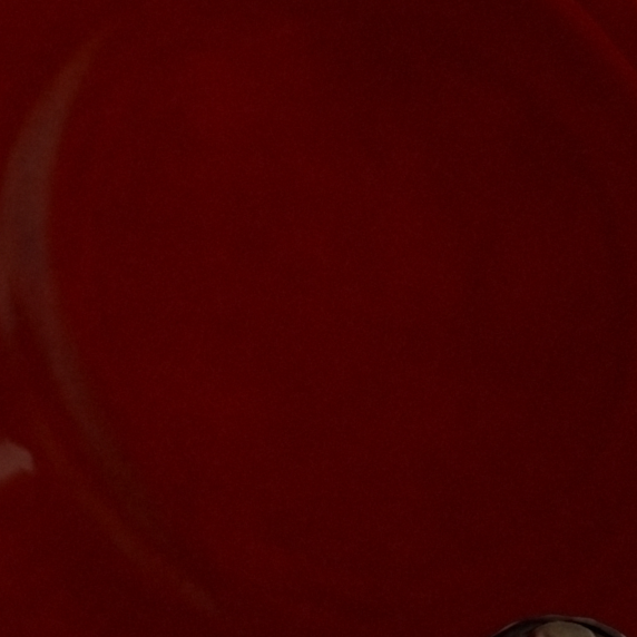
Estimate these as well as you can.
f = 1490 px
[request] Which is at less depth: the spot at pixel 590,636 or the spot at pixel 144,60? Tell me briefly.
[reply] Closer: the spot at pixel 590,636
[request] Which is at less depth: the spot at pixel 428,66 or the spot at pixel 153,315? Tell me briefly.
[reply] Closer: the spot at pixel 428,66
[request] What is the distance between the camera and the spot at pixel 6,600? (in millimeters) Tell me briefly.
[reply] 247 mm.
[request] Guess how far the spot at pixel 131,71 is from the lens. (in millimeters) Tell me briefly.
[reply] 237 mm from the camera.
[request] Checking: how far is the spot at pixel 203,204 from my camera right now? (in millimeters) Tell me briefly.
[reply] About 240 mm from the camera.
